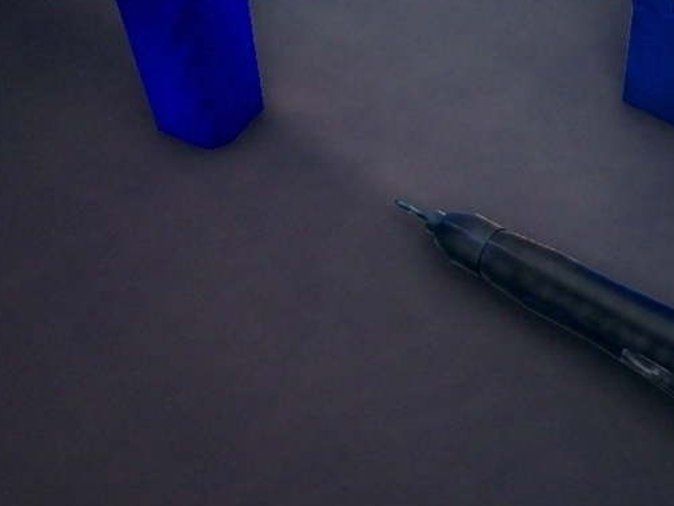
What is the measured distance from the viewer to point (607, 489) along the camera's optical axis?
1.391 ft

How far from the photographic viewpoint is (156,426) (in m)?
0.46

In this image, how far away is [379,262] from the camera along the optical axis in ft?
1.68

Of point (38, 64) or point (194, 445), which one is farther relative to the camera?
point (38, 64)

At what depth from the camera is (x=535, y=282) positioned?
45.9cm

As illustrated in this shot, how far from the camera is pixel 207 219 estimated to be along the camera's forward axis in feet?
1.77

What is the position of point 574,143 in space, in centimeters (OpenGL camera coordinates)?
(13.3, 6.1, -55.4)

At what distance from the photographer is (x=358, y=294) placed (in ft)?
1.64

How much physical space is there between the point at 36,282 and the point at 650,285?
1.025 ft

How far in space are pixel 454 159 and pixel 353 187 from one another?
0.195 feet

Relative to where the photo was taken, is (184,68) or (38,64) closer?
(184,68)

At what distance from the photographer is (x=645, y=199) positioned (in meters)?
0.52

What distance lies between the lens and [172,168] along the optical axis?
565 millimetres

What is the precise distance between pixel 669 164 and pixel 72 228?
1.069ft

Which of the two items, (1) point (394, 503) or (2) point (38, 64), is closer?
(1) point (394, 503)

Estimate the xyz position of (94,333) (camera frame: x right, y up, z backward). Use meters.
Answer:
(-0.120, -0.040, -0.498)

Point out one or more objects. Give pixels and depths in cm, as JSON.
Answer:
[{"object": "blue stool", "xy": [214, 74], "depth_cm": 54.2}]

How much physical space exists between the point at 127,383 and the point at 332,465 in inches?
4.29
